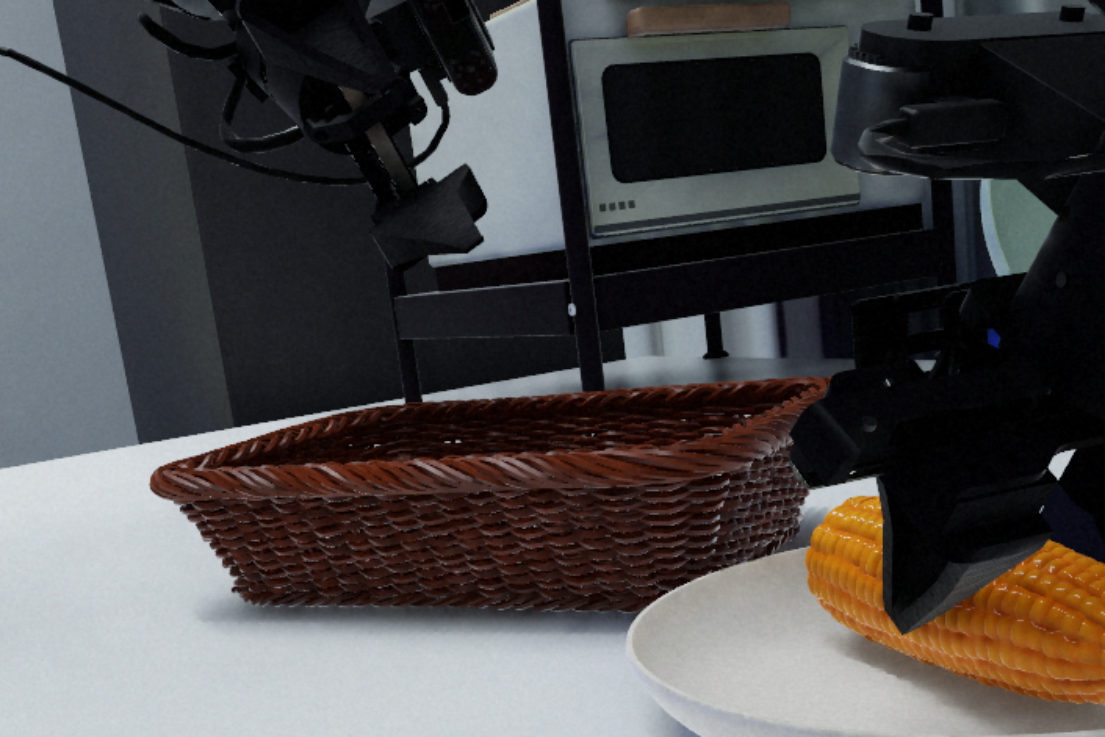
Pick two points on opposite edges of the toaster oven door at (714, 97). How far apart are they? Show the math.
Physical span ≈ 17.0 cm
Edge pixels: (704, 4), (728, 222)
Span in pixels = √((728 - 704)² + (222 - 4)²) = 219 px
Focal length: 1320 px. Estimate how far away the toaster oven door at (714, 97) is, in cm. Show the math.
Depth = focal length · physical span / span in pixels = 1320 · 17.0 / 219 = 102.5 cm
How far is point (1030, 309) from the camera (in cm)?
30.6
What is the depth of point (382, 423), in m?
0.73
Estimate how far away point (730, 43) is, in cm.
107.5
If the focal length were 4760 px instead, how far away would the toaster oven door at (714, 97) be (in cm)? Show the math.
Depth = focal length · physical span / span in pixels = 4760 · 17.0 / 219 = 369.5 cm
